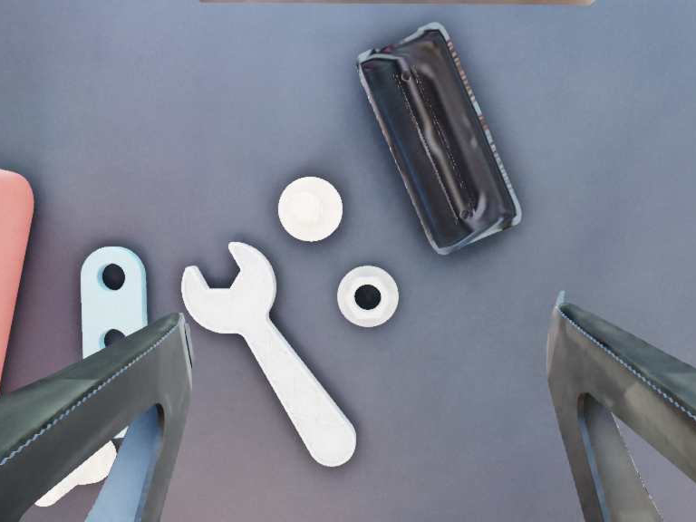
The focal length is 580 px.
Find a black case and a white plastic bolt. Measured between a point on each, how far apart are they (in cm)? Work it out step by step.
Black case: pixel (438, 159), depth ~ 30.8 cm
White plastic bolt: pixel (316, 199), depth ~ 27.7 cm
Difference across the image ~ 6.6 cm
Depth difference = 30.8 - 27.7 = 3.1 cm
Total distance = sqrt(difference across the image**2 + depth difference**2) = sqrt(6.6**2 + 3.1**2) = 7.3 cm
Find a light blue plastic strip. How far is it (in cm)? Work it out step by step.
Location: (107, 313)
Opposite edges: (81, 303), (146, 301)
Size in the image = sqrt((146 - 81)**2 + (303 - 301)**2) = 65 px
Physical size ~ 3.3 cm
Distance = focal length * physical size / size in the image = 580 * 3.3 / 65 = 29.4 cm
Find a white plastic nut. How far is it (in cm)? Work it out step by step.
Location: (351, 312)
Opposite edges: (346, 274), (389, 317)
Size in the image = sqrt((389 - 346)**2 + (317 - 274)**2) = 61 px
Physical size ~ 3.3 cm
Distance = focal length * physical size / size in the image = 580 * 3.3 / 61 = 31.4 cm
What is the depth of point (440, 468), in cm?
31.7
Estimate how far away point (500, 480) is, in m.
0.317
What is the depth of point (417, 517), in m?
0.318
